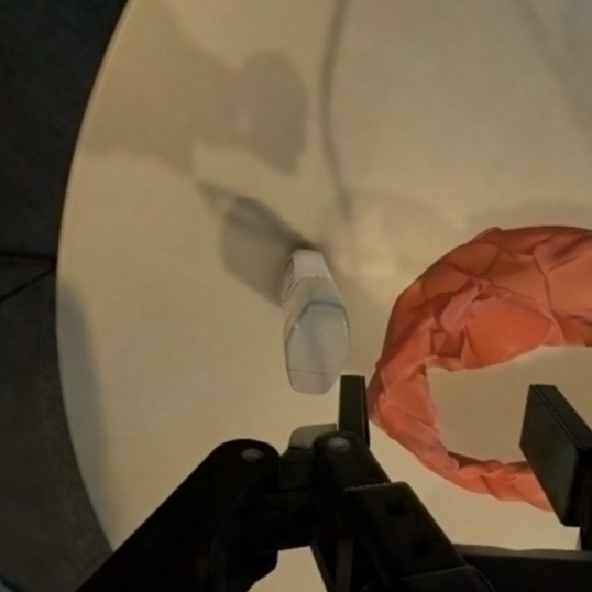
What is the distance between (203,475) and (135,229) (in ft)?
0.900

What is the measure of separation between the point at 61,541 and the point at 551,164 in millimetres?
1777

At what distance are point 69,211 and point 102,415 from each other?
138 millimetres

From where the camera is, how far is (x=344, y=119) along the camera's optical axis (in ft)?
1.135

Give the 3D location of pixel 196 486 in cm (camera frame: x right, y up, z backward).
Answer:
(-1.8, -3.5, -10.5)

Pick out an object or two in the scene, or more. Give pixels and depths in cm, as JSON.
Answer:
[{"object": "white container", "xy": [310, 260], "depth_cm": 33.3}]

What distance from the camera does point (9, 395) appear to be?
1557 millimetres

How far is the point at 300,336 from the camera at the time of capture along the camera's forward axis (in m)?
0.256

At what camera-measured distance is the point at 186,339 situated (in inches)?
15.00

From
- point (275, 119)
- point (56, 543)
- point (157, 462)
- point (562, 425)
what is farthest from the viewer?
point (56, 543)

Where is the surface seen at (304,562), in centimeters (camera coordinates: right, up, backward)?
(0.7, -21.0, -43.8)

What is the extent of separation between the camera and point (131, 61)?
333mm

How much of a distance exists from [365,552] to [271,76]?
29.7 centimetres

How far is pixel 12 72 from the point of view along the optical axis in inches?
52.90

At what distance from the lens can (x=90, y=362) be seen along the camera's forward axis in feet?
1.255

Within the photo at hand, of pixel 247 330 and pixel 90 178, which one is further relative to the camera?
pixel 247 330

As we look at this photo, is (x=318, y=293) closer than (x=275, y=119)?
Yes

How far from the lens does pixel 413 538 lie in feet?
0.278
